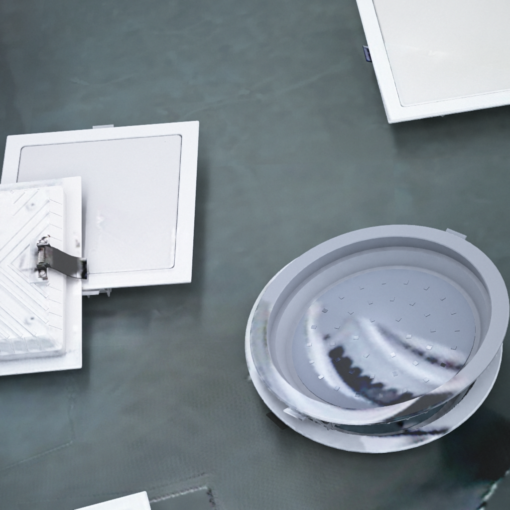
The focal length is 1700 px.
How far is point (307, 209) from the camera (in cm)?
125.4
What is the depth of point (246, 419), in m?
1.15
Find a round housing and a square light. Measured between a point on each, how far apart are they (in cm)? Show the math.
Round housing: at (341, 360), depth ≈ 112.4 cm
Square light: at (151, 277), depth ≈ 118.0 cm
Offset in the image plane ≈ 14.0 cm
Depth offset = 118.0 - 112.4 = 5.6 cm
Total distance = √(offset in the image plane² + depth offset²) = √(14.0² + 5.6²) = 15.1 cm
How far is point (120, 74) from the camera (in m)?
1.35
